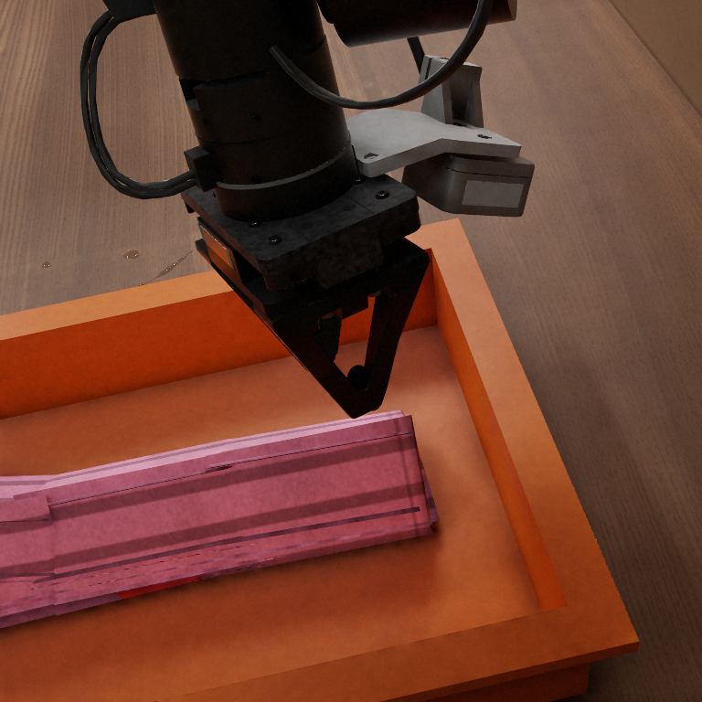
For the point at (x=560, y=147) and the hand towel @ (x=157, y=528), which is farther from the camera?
The point at (x=560, y=147).
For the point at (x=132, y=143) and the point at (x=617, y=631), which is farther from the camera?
The point at (x=132, y=143).
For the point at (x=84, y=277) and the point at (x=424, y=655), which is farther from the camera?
The point at (x=84, y=277).
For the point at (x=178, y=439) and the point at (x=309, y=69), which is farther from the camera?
The point at (x=178, y=439).
